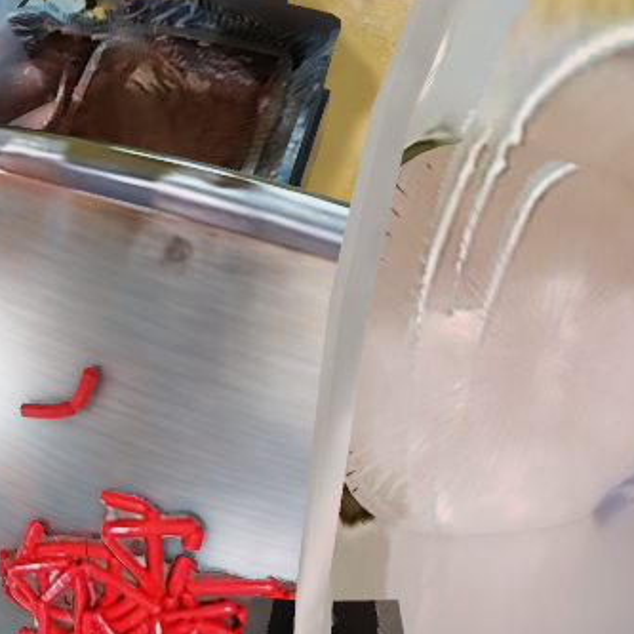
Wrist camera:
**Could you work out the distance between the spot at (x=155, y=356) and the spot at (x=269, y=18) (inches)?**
roughly 20.6 inches

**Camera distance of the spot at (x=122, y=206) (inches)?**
The spot at (x=122, y=206) sits about 13.6 inches away.

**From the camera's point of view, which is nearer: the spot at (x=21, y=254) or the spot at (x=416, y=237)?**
Going with the spot at (x=416, y=237).

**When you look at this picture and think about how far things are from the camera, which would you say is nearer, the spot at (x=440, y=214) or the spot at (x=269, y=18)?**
The spot at (x=440, y=214) is closer to the camera.

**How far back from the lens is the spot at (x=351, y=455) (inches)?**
It's 9.7 inches away.

